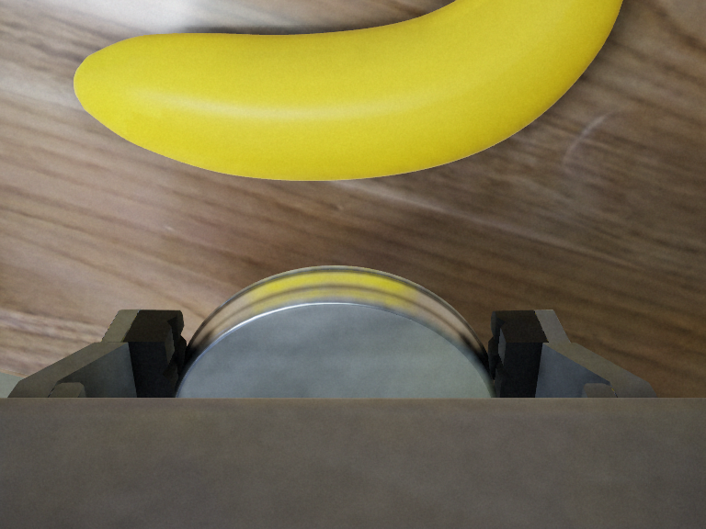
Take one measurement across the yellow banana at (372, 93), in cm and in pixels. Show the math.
True span: about 13.5 cm
Edge pixels: (102, 123), (585, 70)
Span in pixels = sqrt((585 - 102)^2 + (123 - 70)^2) = 486 px
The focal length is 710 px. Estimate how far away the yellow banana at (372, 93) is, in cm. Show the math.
Distance = focal length * true span / span in pixels = 710 * 13.5 / 486 = 19.7 cm
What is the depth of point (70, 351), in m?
0.27
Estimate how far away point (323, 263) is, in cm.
25.0
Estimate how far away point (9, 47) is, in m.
0.22
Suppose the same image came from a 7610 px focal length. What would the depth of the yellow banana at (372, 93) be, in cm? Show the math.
Distance = focal length * true span / span in pixels = 7610 * 13.5 / 486 = 211.4 cm
